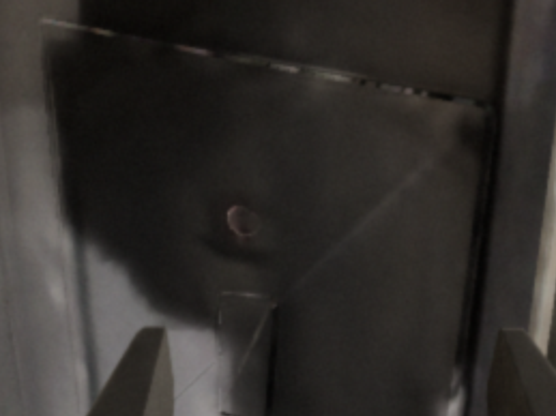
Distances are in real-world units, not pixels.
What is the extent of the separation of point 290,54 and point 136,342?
114 millimetres

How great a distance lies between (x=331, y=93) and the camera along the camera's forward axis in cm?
21.6

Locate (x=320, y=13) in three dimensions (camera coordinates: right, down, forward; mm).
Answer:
(9, -42, 212)

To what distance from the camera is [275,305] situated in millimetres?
249

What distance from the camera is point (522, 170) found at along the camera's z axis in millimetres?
207

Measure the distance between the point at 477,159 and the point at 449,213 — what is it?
0.050 ft

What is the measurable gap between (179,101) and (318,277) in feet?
0.177

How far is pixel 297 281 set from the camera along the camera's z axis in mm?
245

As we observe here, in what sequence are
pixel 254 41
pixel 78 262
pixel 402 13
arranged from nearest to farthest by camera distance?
pixel 402 13 → pixel 254 41 → pixel 78 262

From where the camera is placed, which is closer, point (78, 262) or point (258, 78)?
point (258, 78)

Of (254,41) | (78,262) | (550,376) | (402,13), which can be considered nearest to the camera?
(550,376)

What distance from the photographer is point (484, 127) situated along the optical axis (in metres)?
0.201

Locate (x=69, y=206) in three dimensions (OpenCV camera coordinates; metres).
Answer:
(-0.057, 0.000, 0.272)

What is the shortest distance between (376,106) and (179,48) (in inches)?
2.02

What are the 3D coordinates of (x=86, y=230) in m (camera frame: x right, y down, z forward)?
(-0.052, 0.006, 0.272)

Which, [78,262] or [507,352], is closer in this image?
[507,352]

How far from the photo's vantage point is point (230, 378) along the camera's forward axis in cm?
27.0

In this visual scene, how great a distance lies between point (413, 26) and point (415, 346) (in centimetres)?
7.7

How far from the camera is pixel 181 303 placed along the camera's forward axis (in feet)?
0.877

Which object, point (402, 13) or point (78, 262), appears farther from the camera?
point (78, 262)

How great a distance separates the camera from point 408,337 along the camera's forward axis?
0.772 feet

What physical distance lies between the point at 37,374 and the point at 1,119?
0.085m

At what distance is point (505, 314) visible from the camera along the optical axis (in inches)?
8.86
